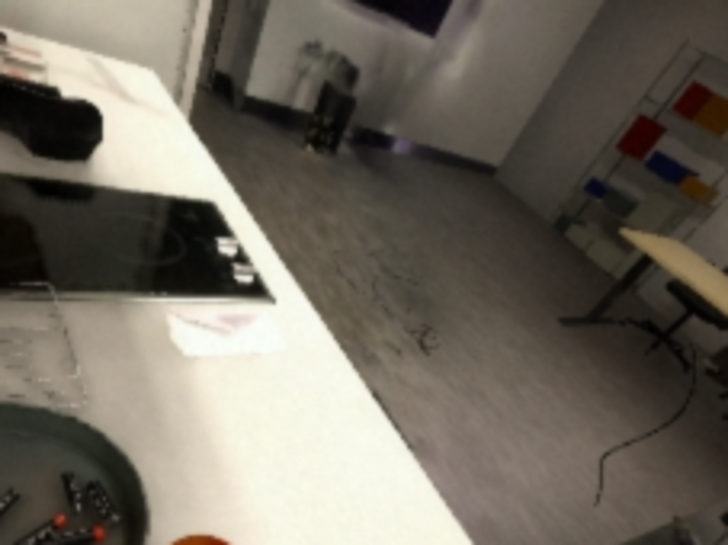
(1) Need to know how much deeper the spot at pixel (97, 40) is than the spot at pixel (120, 434).
(1) 210 cm
(2) 45 cm
(3) 21 cm
(4) 98 cm
Solution: (4)
(2) Of the two, the spot at pixel (152, 155) and the spot at pixel (280, 293), which is closest to the camera?
(1) the spot at pixel (152, 155)
(2) the spot at pixel (280, 293)
Solution: (2)
(3) In this photo, does the spot at pixel (177, 168) lie less than 200 cm from the point the shot was taken from?
(1) No
(2) Yes
Solution: (2)
